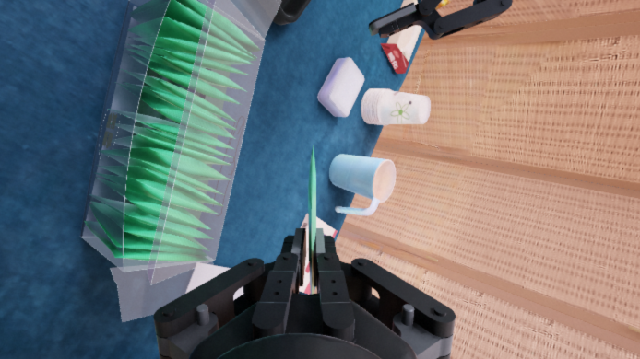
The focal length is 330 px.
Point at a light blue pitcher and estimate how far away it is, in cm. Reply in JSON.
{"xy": [380, 185], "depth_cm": 61.9}
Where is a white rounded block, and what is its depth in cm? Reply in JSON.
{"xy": [344, 80], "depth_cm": 55.2}
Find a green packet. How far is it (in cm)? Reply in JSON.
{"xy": [313, 183], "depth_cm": 21.1}
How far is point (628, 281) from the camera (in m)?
0.85
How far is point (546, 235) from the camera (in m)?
1.00
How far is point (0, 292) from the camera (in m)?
0.29
